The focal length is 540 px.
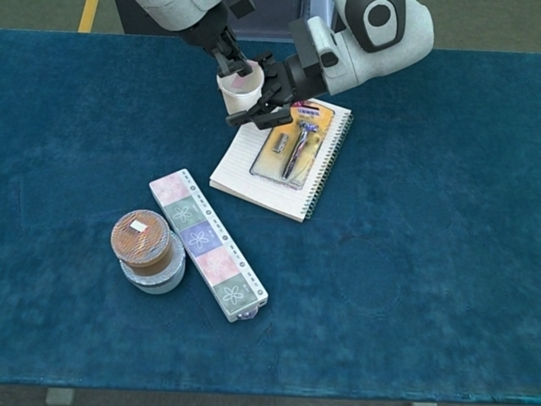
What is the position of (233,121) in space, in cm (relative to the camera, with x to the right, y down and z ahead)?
(-5.9, -13.1, 87.1)

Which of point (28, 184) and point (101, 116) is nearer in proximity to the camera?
point (28, 184)

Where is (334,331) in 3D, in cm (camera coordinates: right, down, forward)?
(10.0, 20.1, 85.0)

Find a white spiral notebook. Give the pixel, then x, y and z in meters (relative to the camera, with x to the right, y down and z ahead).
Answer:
(240, 157), at (-0.055, -0.081, 0.979)

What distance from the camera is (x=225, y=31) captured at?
730mm

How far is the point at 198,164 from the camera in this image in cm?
98.0

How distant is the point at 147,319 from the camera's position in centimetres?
85.1

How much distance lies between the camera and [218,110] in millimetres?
1034

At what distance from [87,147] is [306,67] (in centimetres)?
44.7

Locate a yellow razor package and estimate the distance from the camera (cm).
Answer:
(297, 154), 96.0 cm

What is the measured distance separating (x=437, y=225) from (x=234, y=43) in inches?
18.25

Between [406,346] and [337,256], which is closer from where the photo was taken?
[406,346]

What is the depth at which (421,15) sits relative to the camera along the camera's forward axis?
797mm

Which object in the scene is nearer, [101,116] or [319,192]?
[319,192]

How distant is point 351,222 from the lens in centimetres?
93.5

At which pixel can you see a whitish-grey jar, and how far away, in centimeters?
[170,286], 84.8 centimeters

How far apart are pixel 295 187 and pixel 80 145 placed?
1.316 feet

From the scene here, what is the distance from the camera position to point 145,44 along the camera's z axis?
1.105m

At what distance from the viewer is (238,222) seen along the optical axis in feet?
3.050

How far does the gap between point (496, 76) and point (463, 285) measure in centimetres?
45.7
